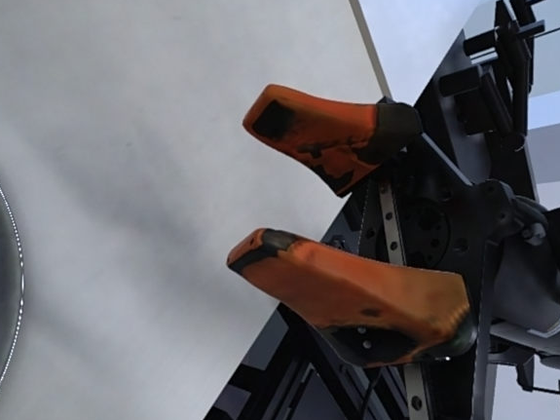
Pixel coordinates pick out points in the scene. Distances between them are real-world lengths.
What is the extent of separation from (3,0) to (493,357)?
0.442 meters

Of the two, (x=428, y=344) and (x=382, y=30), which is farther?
(x=382, y=30)

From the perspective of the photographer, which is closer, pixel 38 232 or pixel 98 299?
pixel 38 232

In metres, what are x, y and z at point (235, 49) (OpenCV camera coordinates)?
(-0.050, -0.169, 0.363)

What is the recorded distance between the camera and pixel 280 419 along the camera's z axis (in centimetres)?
38.7

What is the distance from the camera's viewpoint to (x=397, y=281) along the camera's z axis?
0.385 feet

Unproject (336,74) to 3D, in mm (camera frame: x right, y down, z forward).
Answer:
(79, -200, 525)

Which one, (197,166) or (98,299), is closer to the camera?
(98,299)

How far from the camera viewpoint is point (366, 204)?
0.656 feet

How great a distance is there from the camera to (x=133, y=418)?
0.243 meters

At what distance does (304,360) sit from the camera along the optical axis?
431 millimetres

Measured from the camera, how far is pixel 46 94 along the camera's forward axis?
0.711 ft

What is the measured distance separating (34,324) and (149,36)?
23.6cm

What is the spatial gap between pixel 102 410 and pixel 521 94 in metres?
1.541

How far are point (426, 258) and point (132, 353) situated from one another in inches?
8.28

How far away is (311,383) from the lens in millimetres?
425

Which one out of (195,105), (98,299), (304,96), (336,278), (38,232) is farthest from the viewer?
(195,105)

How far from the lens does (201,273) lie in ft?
0.990

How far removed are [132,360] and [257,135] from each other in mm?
196

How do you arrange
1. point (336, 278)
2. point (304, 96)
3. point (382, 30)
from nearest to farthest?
point (336, 278), point (304, 96), point (382, 30)

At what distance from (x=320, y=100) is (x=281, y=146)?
2.7 centimetres

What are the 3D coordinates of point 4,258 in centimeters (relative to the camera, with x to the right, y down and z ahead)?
(-15.9, 2.8, 18.4)

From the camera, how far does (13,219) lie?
18.3 cm
